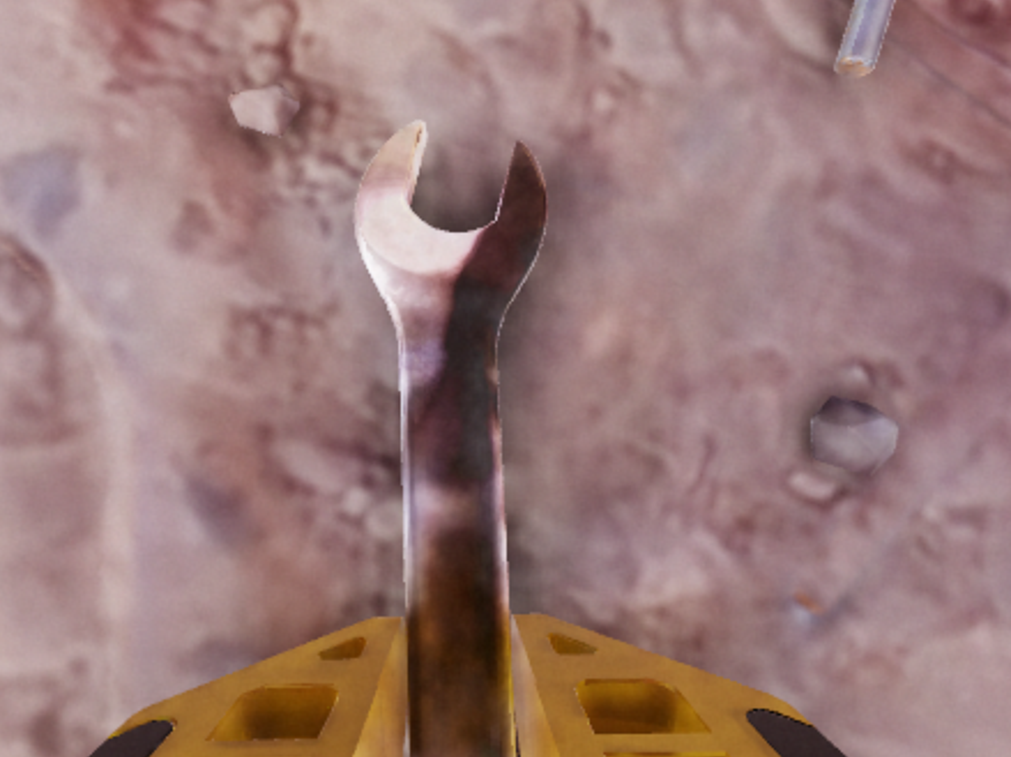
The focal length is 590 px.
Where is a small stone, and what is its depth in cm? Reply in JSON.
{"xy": [862, 429], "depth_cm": 9.5}
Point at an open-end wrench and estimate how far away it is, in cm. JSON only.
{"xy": [434, 284], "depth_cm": 8.9}
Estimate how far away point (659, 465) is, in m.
0.10
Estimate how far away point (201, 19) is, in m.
0.11
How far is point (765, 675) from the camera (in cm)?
9.8
